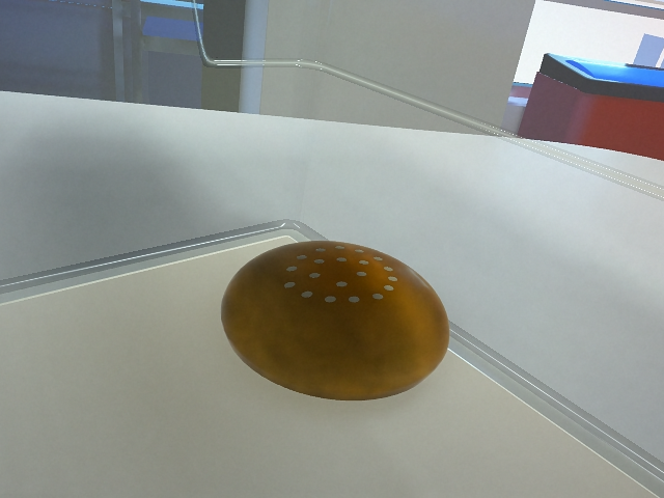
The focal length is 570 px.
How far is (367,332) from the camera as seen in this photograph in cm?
15.5

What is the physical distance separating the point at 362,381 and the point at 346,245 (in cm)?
5.6

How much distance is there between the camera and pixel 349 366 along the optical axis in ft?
0.491

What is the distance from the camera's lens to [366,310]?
15.9 cm

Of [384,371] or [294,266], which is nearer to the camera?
[384,371]

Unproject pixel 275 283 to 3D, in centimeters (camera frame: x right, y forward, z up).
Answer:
(-1.6, 16.7, -1.0)

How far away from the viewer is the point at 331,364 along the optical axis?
0.490ft

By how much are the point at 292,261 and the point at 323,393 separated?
0.143ft

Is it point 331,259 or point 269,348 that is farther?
point 331,259

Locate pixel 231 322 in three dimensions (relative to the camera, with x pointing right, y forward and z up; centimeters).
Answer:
(-2.8, 16.3, -2.1)

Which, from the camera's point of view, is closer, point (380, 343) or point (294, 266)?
point (380, 343)

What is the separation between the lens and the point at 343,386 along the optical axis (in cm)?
15.0

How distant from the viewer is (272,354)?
0.501 ft

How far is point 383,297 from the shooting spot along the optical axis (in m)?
0.166

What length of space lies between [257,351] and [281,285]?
0.068 ft

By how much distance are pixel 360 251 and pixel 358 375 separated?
5.0 centimetres

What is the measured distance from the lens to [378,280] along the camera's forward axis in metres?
0.172
